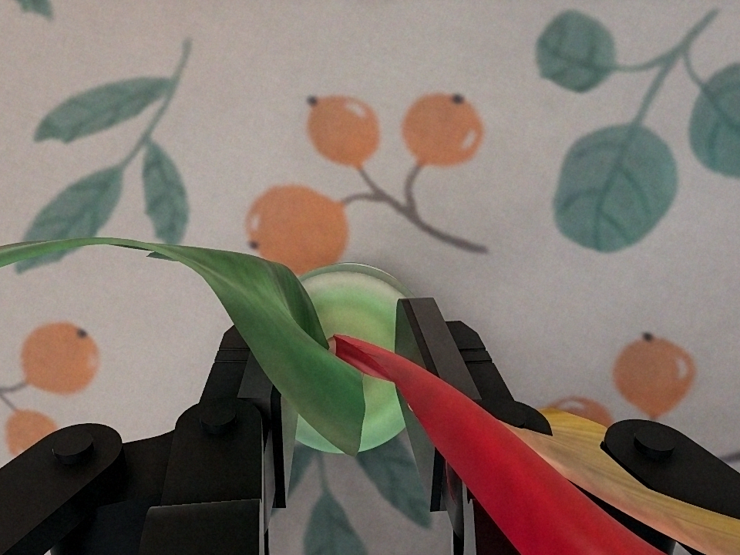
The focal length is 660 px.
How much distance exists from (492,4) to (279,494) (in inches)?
5.81

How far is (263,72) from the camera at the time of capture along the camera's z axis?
18.8cm

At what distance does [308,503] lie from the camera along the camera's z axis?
0.628 feet

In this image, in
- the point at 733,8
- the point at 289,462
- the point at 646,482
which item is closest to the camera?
the point at 646,482

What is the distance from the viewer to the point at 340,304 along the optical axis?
0.463 ft

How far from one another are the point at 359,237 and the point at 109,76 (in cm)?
8.7

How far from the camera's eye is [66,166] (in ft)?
0.620

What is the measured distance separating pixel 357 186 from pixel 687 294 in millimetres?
98

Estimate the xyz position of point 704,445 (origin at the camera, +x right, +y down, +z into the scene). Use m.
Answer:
(0.094, 0.047, 0.190)

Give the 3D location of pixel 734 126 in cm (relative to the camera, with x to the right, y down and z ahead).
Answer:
(10.0, -4.2, 18.6)

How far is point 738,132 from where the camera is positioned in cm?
18.6

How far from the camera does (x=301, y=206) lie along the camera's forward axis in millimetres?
189

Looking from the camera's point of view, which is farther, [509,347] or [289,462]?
[509,347]

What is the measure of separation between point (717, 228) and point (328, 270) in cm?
11.5

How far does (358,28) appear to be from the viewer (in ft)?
0.617

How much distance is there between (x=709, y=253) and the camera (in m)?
0.188
